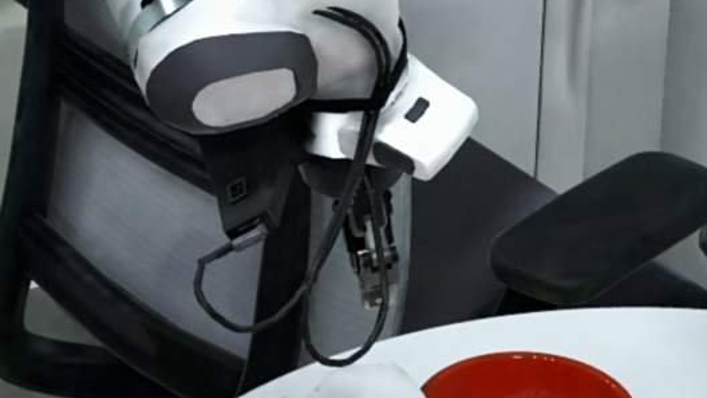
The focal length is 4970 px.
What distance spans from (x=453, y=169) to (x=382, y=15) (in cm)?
130.5

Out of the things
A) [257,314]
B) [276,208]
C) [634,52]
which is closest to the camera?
[276,208]

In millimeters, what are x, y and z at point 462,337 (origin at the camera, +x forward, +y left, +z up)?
(3824, -84, -106)

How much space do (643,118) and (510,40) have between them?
0.671 feet

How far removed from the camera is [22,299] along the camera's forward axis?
4288 millimetres

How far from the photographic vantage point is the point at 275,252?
398.3cm

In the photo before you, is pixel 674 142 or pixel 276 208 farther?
pixel 674 142

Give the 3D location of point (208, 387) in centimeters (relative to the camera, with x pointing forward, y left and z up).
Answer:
(409.6, 12.0, -15.6)

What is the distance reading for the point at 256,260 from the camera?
4079 mm

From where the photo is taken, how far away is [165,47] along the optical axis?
125.26 inches

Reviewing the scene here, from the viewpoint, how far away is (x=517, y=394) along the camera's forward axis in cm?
370.2

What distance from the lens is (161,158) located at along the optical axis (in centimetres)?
411.1

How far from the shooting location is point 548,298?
12.892 feet

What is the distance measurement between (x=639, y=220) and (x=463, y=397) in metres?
0.38

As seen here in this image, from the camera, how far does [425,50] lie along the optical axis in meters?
4.67

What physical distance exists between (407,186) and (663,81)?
3.046 feet

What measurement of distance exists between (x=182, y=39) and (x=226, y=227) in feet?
0.49

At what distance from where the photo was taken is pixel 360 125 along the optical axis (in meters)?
3.25

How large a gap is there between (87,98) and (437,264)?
380 mm

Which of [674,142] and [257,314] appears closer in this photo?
[257,314]

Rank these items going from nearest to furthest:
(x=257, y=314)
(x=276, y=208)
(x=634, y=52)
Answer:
(x=276, y=208) < (x=257, y=314) < (x=634, y=52)

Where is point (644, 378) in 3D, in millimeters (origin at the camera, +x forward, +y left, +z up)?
(3784, -222, -137)
